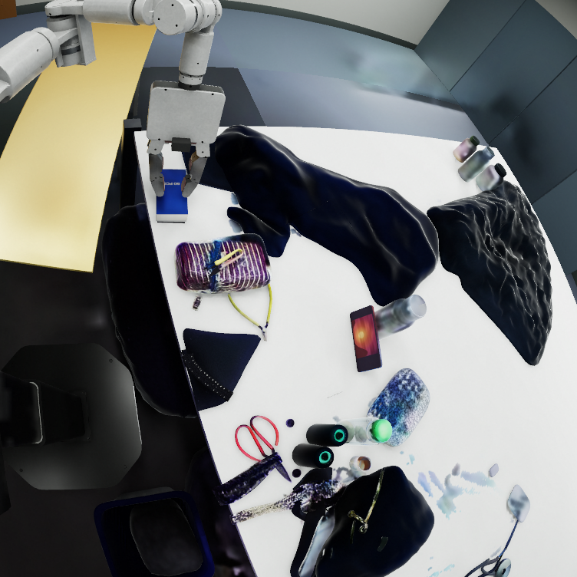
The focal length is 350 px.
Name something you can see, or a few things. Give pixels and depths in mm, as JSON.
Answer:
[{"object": "speckled strip", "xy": [309, 497], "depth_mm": 721}, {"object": "black thread spool", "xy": [314, 455], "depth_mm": 666}, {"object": "large black garment", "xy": [381, 229], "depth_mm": 1079}, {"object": "black handbag", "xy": [399, 525], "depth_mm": 646}]

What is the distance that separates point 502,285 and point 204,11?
1.316m

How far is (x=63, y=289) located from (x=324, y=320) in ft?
3.874

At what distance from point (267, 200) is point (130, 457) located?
3.116 feet

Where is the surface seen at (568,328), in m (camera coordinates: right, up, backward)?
(1.521, -0.241, -1.485)

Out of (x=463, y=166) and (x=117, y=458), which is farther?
(x=463, y=166)

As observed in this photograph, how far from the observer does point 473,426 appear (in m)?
0.992

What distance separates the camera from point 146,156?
89.0cm

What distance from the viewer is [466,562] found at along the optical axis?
0.802 m

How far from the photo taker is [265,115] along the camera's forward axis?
7.372 feet

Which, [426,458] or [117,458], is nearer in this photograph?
[426,458]

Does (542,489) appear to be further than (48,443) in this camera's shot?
Yes

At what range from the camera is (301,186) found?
0.995m

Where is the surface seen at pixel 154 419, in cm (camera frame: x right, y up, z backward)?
(-54.5, -55.7, -132.6)

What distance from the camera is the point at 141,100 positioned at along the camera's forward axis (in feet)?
6.230

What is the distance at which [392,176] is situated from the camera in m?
1.272

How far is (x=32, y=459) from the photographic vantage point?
34.03 inches

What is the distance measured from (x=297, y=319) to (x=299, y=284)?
0.324ft
